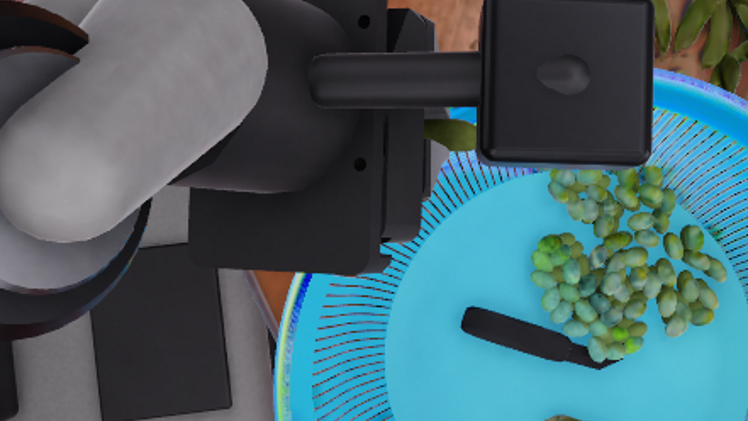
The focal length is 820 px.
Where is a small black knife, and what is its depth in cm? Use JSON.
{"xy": [491, 331], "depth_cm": 43.4}
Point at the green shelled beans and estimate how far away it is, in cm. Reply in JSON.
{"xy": [602, 297], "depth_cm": 43.7}
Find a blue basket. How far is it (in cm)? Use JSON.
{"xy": [431, 367], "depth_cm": 44.2}
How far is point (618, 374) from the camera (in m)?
0.448
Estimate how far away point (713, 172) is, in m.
0.412
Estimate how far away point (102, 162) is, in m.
0.130
